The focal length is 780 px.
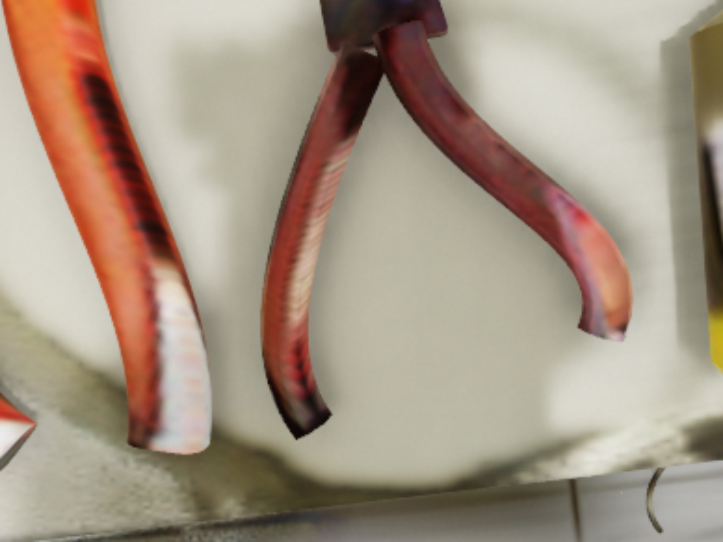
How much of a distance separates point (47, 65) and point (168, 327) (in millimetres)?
63

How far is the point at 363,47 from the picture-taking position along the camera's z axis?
17.4 cm

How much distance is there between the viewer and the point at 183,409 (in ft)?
0.603

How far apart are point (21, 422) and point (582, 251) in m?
0.140

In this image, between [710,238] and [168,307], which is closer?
[710,238]

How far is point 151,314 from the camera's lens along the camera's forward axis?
7.15 inches

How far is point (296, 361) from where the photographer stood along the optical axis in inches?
7.17

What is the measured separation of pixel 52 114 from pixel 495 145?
9.7cm

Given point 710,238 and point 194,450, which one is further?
point 194,450

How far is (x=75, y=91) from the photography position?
177mm

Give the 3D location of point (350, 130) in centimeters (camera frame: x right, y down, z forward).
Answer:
(-0.2, -3.1, 17.3)

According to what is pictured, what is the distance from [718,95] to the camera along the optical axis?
148 millimetres

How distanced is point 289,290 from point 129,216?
0.039 meters

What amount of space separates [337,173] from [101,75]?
57 millimetres

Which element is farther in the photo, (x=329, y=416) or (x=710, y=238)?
(x=329, y=416)

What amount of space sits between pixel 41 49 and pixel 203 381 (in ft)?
0.267

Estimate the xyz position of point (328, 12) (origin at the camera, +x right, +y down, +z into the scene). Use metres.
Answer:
(-0.007, -0.056, 0.172)

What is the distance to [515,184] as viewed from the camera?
16.7 centimetres

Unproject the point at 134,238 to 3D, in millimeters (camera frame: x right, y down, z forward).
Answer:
(-51, -7, 180)

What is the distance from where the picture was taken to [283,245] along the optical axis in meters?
0.178

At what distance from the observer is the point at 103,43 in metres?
0.184
